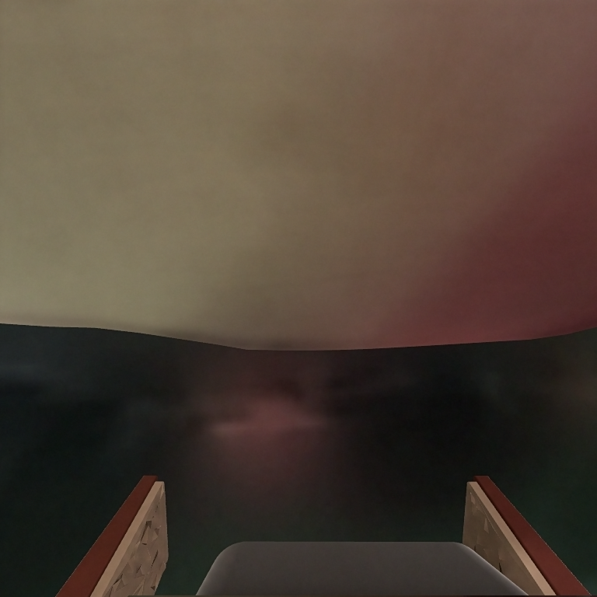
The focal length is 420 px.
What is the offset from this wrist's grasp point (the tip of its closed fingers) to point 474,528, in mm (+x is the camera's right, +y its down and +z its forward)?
(38, -2, -7)

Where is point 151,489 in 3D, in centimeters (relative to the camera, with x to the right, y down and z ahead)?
(-3.6, 4.6, 10.2)

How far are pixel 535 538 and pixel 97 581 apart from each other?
3.32 inches

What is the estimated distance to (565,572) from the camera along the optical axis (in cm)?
7.7

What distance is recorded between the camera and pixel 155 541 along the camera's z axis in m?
0.097

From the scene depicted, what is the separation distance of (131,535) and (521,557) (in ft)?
0.254

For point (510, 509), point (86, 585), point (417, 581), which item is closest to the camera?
point (417, 581)

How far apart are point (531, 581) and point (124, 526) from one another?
80 millimetres

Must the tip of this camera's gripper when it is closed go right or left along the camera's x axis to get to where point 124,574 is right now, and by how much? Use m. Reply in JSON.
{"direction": "left", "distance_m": 0.038}

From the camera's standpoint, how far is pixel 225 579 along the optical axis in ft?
0.095

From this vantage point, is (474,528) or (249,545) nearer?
(249,545)

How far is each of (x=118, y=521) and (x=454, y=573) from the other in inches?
3.26

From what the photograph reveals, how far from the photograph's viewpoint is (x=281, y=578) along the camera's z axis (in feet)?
0.095

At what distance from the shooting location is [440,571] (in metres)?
0.030

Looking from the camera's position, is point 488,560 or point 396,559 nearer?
point 396,559

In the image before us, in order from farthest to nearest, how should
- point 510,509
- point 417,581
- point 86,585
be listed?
point 510,509 → point 86,585 → point 417,581

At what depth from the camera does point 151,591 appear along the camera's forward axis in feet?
0.318

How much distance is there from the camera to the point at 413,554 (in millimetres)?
34

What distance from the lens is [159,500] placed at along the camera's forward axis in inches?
4.03

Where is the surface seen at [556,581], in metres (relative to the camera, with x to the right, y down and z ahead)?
(0.046, 0.050, 0.075)

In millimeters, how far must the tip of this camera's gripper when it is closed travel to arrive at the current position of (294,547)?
81

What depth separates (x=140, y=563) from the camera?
9.0 cm

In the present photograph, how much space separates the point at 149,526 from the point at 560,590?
8.2 cm

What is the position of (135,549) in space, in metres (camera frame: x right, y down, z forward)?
(-0.033, 0.052, 0.087)
